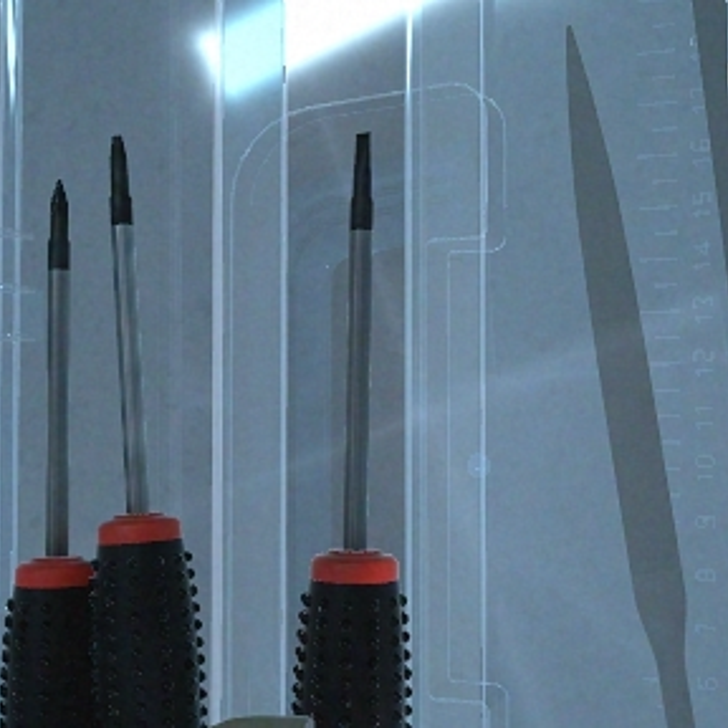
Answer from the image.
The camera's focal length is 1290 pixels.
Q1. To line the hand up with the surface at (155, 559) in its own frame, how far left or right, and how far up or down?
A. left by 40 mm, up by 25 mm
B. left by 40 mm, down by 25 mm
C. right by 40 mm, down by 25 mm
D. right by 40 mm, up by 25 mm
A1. B

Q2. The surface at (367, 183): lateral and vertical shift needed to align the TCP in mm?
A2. Left by 15 mm, up by 17 mm

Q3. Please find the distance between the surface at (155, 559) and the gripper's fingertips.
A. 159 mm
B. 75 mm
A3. B

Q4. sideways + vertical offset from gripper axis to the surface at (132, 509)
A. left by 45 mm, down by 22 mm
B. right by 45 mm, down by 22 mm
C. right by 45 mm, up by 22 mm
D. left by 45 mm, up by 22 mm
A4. A

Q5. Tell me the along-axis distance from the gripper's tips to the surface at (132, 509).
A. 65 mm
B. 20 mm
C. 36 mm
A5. A

